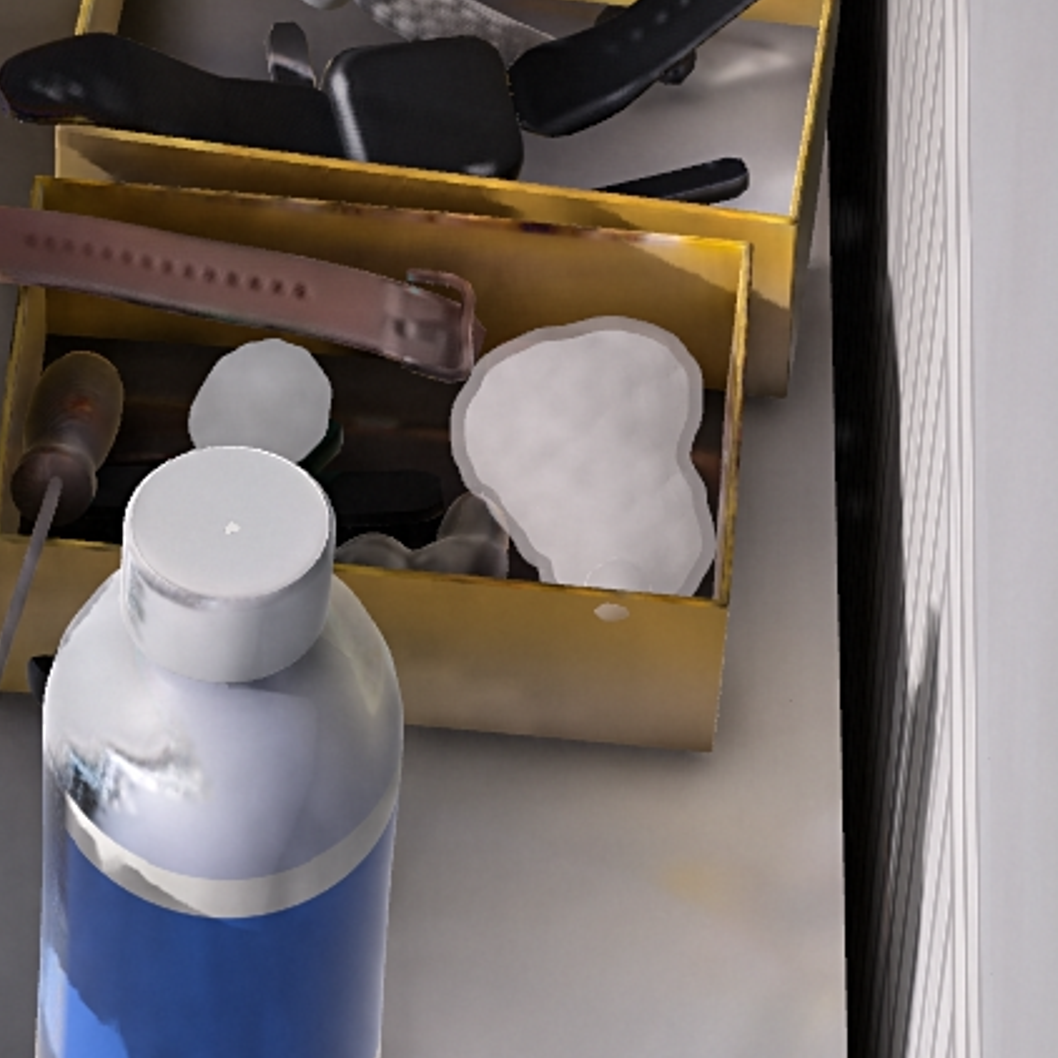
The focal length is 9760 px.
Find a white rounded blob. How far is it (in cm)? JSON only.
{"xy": [567, 452], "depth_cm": 189.6}
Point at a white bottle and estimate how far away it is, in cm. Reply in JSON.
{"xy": [251, 918], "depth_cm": 173.0}
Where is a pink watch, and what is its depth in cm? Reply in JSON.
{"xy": [16, 236], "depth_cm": 191.3}
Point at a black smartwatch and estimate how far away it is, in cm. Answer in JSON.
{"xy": [570, 89], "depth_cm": 199.4}
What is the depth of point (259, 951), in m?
1.739
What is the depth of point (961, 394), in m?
1.752
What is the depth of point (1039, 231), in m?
1.581
